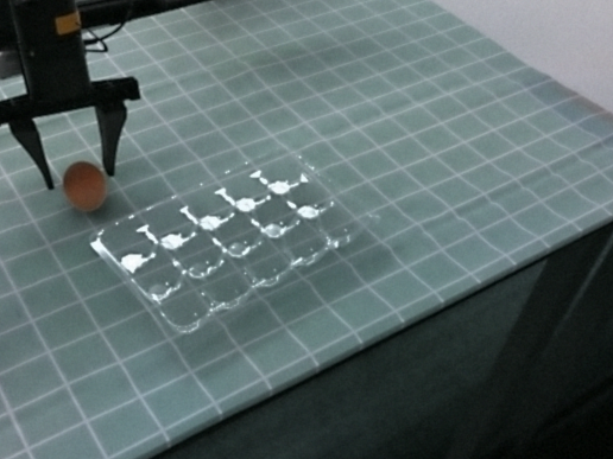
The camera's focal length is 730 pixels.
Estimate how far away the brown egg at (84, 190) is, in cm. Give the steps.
Physical size ≈ 5.0 cm
Edge pixels: (84, 161), (84, 210)
Size in pixels = 210 - 161 = 49 px
Distance from the camera = focal length × physical size / size in pixels = 730 × 5.0 / 49 = 74.5 cm
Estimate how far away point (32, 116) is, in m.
0.685
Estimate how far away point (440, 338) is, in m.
1.583
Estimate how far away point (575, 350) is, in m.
1.122
